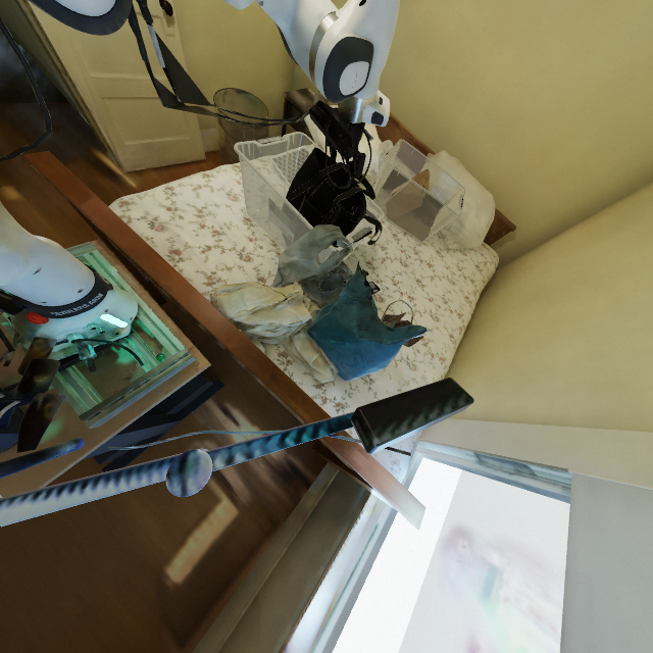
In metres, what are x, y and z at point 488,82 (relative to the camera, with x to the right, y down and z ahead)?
(1.092, -1.650, 1.314)

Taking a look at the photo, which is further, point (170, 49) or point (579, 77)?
point (170, 49)

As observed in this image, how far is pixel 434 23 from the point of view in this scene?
131.9cm

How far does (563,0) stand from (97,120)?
2.855m

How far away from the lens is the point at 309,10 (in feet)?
1.115

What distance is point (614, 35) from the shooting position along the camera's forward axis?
0.993 metres

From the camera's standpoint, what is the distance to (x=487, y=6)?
3.823 ft

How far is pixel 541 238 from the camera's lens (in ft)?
5.170

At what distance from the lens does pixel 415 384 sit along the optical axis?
91.9 centimetres

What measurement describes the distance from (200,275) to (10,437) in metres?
0.569

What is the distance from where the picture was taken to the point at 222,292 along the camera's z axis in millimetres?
640

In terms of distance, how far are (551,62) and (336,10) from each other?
5.971 feet

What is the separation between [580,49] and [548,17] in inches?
9.73

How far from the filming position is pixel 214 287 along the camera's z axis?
746mm

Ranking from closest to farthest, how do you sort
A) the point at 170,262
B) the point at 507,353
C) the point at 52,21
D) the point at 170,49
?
the point at 170,262 < the point at 507,353 < the point at 52,21 < the point at 170,49

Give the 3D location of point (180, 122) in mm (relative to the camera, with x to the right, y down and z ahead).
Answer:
(-1229, -1708, 1634)

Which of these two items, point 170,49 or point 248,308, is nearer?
point 248,308
